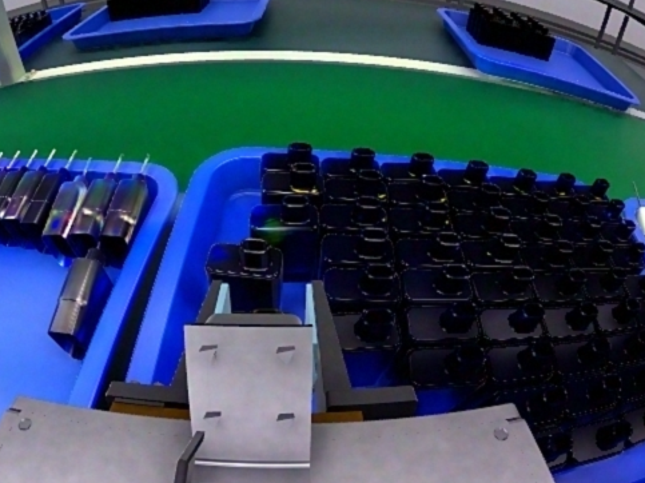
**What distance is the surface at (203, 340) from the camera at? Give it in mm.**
77

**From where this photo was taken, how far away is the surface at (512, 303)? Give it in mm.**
212

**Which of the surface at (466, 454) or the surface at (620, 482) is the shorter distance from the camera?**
surface at (466, 454)

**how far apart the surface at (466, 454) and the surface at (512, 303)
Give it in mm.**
148

